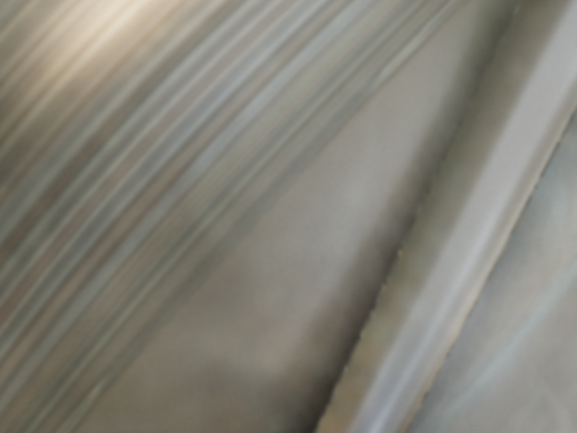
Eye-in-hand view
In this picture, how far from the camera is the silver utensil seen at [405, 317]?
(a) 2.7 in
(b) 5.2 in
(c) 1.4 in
a
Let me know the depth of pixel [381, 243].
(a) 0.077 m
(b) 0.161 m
a
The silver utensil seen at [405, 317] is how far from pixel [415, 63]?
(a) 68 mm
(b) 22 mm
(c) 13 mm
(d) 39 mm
d
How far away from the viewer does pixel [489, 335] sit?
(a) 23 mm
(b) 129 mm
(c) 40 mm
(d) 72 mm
d
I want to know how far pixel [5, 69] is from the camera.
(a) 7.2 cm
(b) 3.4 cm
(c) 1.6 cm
a
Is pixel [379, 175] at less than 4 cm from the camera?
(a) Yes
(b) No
b
